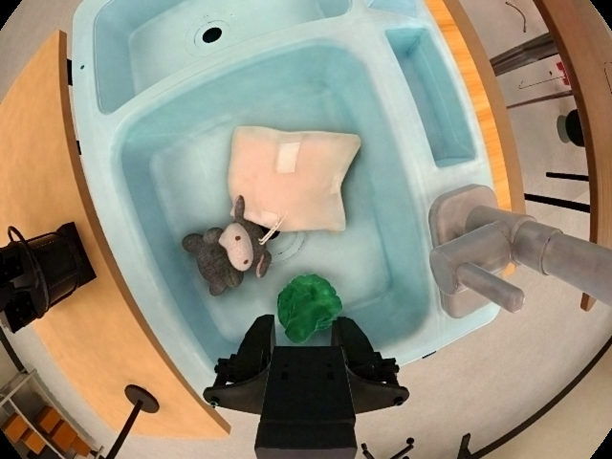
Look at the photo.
Q: What's the depth of the beige cloth pouch near [296, 186] in this frame? Reply in plain English.
A: 16.8 centimeters from the camera.
Q: What's the camera's distance to the grey plush mouse near [220, 264]? Reply in plain English.
A: Its depth is about 18.1 centimeters.
Q: From the camera, how far is the grey toy faucet near [461, 265]? Reply in plain English.
A: Maybe 9.0 centimeters.
Q: Check which of the point at [426, 189] and the green broccoli near [308, 308] is farther from the camera. Reply in plain English.
A: Farther: the green broccoli near [308, 308]
Q: What distance separates the green broccoli near [308, 308] from the beige cloth pouch near [296, 186]? Reply in plain English.
A: ~8.4 centimeters
Q: What depth does the camera see the point at [119, 185] at? Reply in plain English.
A: 13.2 centimeters.
